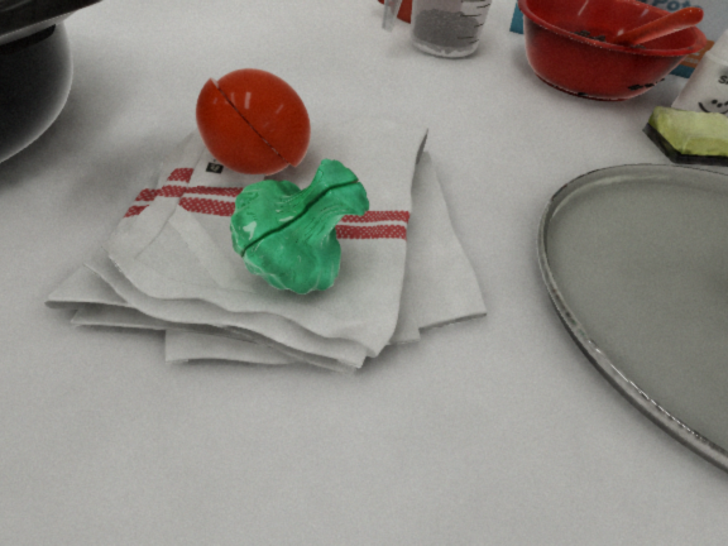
Along the viewing direction, how far away is the green toy broccoli at (x=249, y=216)?
[A] 12in
[B] 8in
=> [B]
Along the viewing direction, how far away is the white small bottle at (x=713, y=72)?
[A] 31in
[B] 8in
[C] 16in
=> [C]
Along the viewing direction, how far away is the red ball at (x=218, y=110)?
[A] 10in
[B] 17in
=> [A]
Along the viewing direction, how far away is the yellow-green sponge at (x=724, y=134)?
[A] 24in
[B] 15in
=> [B]
